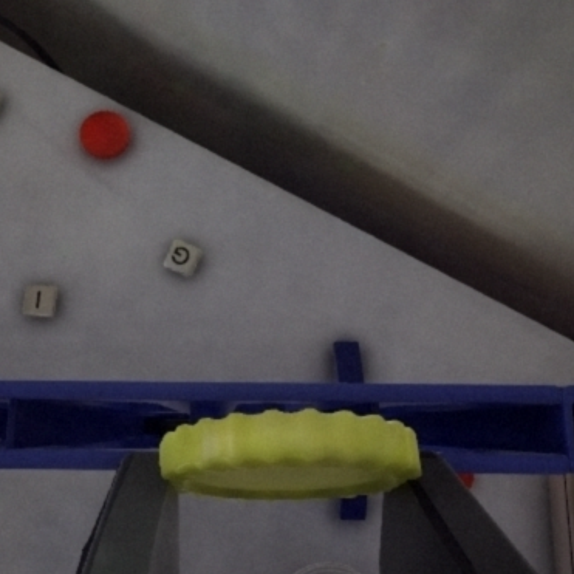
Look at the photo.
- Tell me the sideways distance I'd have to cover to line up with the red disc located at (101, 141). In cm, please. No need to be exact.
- Left by 9 cm
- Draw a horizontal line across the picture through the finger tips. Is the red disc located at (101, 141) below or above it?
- Above
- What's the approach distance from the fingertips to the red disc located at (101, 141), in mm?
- 321 mm
